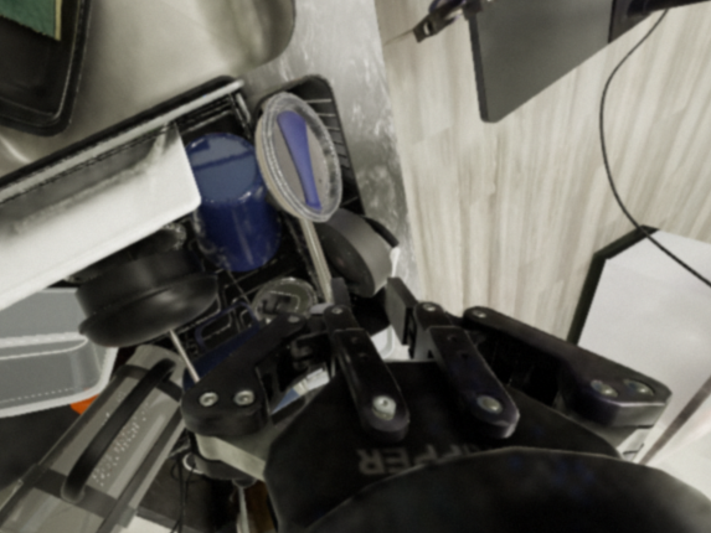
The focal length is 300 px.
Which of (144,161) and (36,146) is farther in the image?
(36,146)

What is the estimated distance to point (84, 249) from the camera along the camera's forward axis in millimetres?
147

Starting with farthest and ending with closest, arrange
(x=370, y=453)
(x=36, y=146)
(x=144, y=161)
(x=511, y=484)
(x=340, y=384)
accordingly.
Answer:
(x=36, y=146) > (x=144, y=161) > (x=340, y=384) > (x=370, y=453) > (x=511, y=484)

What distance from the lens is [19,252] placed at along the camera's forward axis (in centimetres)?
16.3

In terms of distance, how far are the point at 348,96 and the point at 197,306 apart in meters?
0.313

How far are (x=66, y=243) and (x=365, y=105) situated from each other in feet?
1.159

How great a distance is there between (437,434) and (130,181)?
0.818ft

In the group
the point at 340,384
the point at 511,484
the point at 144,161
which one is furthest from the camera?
the point at 144,161

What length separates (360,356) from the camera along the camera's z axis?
0.089 metres

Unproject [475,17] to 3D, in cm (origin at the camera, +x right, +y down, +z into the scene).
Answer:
(15.1, -32.6, 46.2)

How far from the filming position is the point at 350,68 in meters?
0.372

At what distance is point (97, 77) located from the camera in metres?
0.362

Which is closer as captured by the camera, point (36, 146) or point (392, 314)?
point (392, 314)

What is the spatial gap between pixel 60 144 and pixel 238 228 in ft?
1.233

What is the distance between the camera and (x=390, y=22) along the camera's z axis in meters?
1.198

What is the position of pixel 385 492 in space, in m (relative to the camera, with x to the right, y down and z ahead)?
(0.004, 0.031, 0.038)

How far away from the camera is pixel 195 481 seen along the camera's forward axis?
52.6 centimetres

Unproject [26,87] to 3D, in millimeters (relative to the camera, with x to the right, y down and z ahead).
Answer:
(-403, -217, 324)

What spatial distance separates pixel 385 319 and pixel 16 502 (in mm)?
362

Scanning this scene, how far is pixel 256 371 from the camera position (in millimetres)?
85

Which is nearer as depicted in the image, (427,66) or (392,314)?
(392,314)

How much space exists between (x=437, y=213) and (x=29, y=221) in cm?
166.5

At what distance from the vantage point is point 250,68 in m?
0.435
